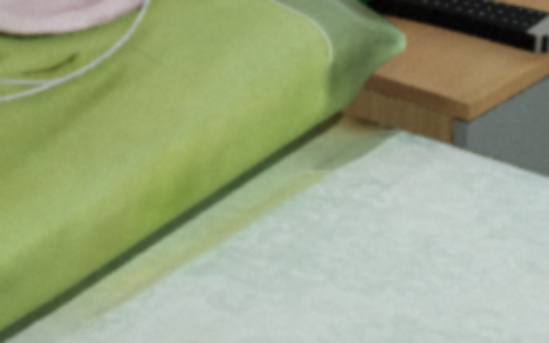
Compare the pink sleep mask at (53, 3) with the black tv remote at (407, 1): which one is closer to the camera?

That would be the pink sleep mask.

In this picture, how far from the camera is the spot at pixel (524, 45) (metres)?

Roughly 3.64 m from the viewpoint.

Give me the depth of the spot at pixel (78, 9). [metres]

Its depth is about 3.17 m.

Tell me how far into the scene the spot at pixel (49, 144) sits, measured from the camera. [metres]

Around 3.03 m.

The black tv remote at (407, 1) to the spot at pixel (125, 205), how far (metres)?

Roughly 0.72 m in a straight line.

